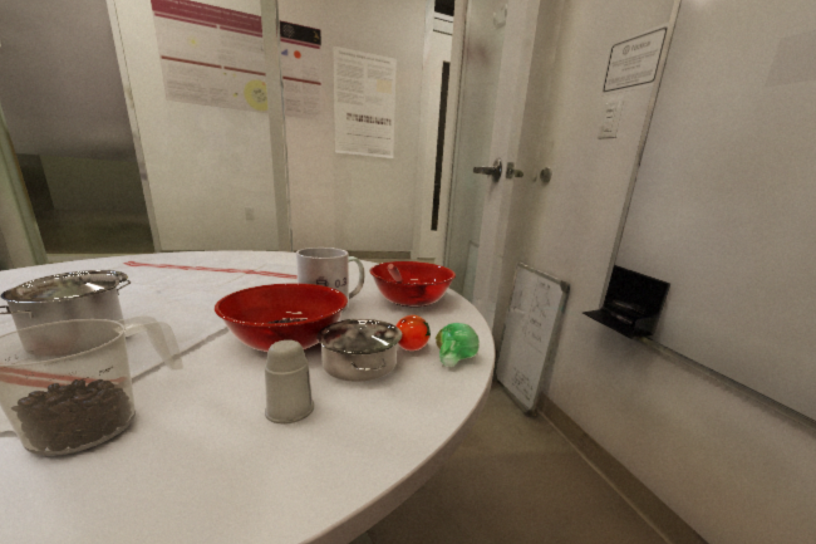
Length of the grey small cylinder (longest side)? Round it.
8 cm
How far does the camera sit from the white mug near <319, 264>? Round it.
55 cm
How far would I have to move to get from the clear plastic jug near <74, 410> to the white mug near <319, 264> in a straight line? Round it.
33 cm
